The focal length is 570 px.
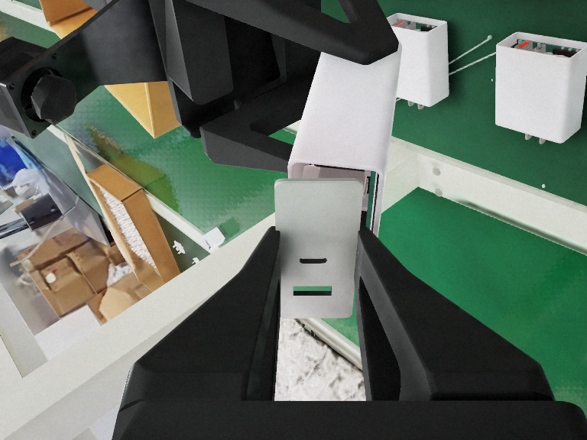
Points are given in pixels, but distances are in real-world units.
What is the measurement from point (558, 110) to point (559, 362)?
29.1 centimetres

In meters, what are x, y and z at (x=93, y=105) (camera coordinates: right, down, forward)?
(-0.490, -0.280, 1.400)

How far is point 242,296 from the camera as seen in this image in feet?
0.38

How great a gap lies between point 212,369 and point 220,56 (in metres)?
0.17

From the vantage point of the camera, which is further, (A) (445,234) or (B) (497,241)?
(A) (445,234)

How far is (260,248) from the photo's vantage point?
14.1 cm

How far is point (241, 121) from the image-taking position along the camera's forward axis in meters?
0.25

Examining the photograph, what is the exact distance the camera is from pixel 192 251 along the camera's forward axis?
139.2 cm

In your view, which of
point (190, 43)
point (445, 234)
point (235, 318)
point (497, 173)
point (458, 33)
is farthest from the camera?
point (445, 234)

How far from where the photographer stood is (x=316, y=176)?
16.8 centimetres

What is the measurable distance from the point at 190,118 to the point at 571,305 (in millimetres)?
395

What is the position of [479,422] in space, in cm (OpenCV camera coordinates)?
(2.7, 2.9, 8.3)

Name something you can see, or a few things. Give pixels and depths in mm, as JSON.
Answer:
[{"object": "white faceplate", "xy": [335, 208], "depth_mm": 150}, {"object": "white charger shell", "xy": [524, 82], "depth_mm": 385}]

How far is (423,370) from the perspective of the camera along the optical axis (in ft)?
0.30

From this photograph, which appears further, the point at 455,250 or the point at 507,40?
the point at 455,250

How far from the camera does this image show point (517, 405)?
84mm

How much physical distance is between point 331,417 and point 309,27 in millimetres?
130

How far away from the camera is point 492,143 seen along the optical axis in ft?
1.54
